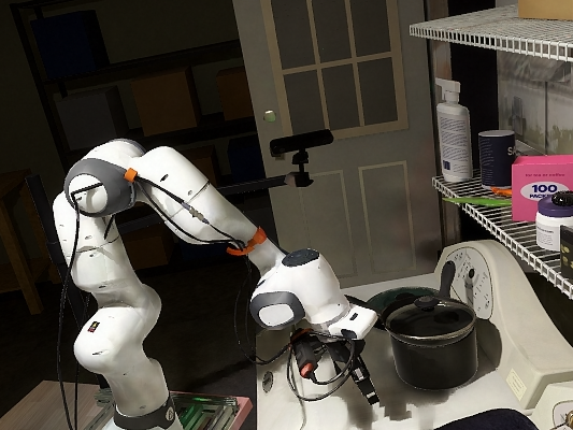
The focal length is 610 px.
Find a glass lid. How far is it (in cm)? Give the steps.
Pixel: (458, 318)
Edges: (387, 318), (476, 318)
Size in pixels = 476 − 387 = 89 px
True size ≈ 18.9 cm
Depth = focal length × true size / size in pixels = 610 × 18.9 / 89 = 129.5 cm
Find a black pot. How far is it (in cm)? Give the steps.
Pixel: (414, 368)
Edges: (394, 364), (477, 355)
Size in pixels = √((477 − 394)² + (364 − 355)²) = 83 px
True size ≈ 17.6 cm
Depth = focal length × true size / size in pixels = 610 × 17.6 / 83 = 129.3 cm
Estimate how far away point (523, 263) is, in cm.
202.9
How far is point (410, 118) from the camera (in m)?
2.716
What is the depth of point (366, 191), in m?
2.870
